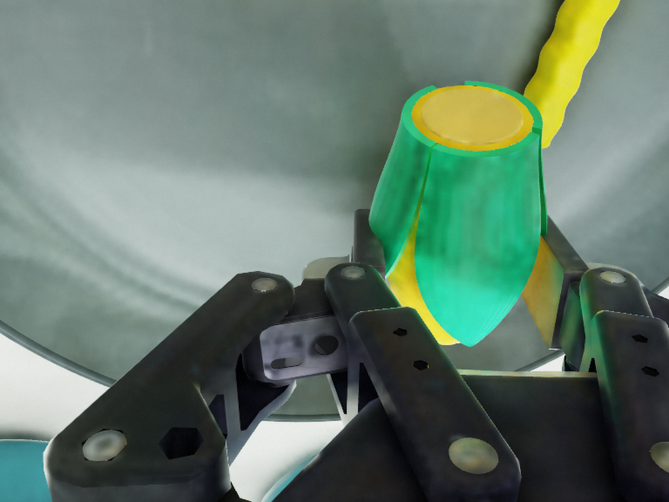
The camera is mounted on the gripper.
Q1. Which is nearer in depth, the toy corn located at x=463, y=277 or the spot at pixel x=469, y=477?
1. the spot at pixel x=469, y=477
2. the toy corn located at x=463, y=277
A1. 1

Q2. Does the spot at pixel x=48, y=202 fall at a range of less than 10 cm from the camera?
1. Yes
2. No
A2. 2

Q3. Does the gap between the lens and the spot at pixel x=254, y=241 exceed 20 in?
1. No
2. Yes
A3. 1

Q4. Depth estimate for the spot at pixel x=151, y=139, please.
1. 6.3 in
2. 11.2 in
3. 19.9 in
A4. 1

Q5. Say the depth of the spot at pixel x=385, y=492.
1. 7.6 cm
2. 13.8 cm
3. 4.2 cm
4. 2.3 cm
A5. 1

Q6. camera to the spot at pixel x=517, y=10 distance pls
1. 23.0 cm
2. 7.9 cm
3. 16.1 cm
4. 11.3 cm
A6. 3

